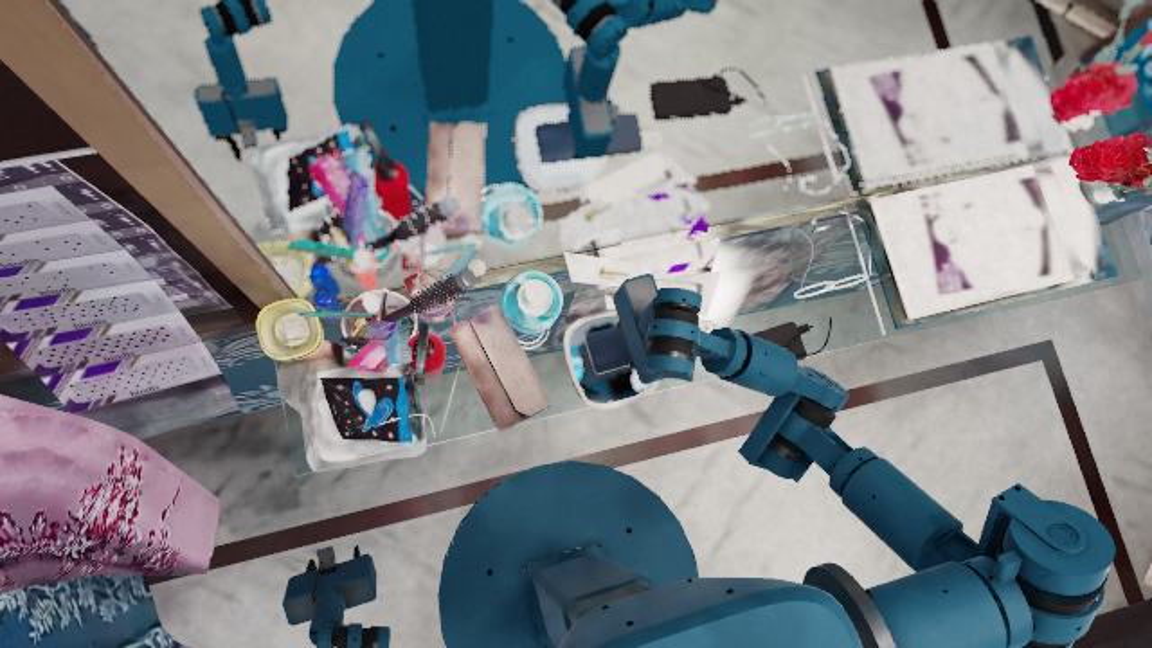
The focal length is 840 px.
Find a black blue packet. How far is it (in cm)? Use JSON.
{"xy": [348, 400], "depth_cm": 124.0}
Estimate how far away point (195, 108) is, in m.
0.675
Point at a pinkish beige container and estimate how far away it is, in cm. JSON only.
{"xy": [517, 395], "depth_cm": 130.7}
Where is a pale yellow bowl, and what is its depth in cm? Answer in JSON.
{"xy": [297, 330], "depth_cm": 125.7}
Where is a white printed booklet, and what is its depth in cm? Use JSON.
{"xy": [920, 276], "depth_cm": 143.8}
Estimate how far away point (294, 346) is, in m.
1.265
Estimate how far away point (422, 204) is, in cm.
100.5
